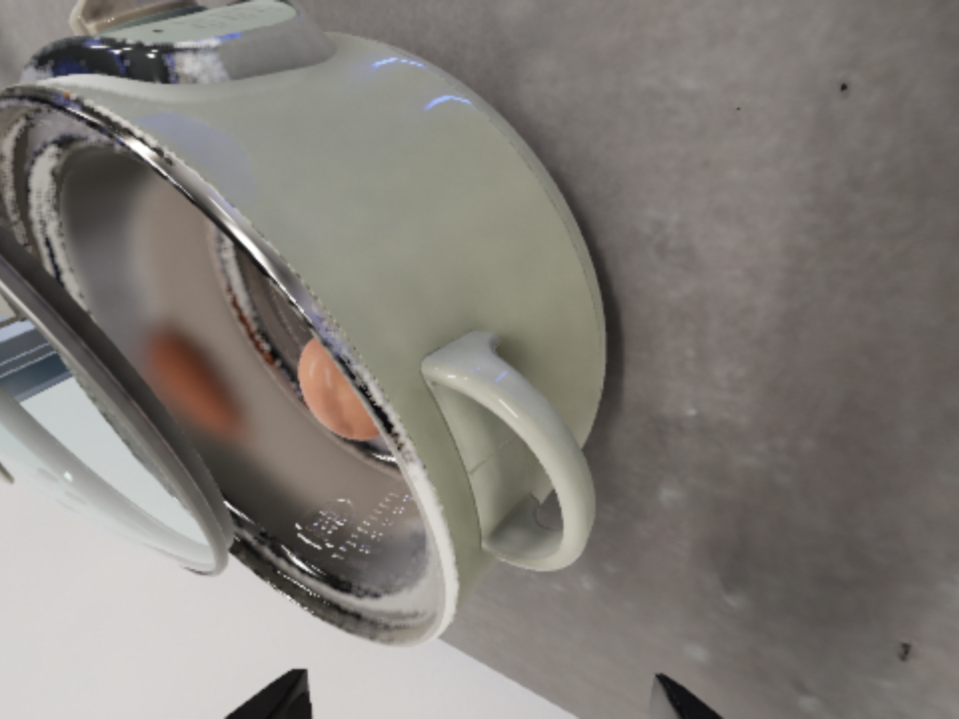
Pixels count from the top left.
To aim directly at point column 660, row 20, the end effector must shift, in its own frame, up.
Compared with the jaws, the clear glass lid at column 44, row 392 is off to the left.
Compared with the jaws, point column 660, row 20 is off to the right.
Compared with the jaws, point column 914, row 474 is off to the right.
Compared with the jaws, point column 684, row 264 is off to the right.
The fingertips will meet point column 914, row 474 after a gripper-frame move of 6.5in to the right, 0.4in down and 4.0in forward.
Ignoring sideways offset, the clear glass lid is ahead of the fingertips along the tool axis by 2.5in.
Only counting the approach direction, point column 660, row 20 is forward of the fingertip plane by 4.3in.
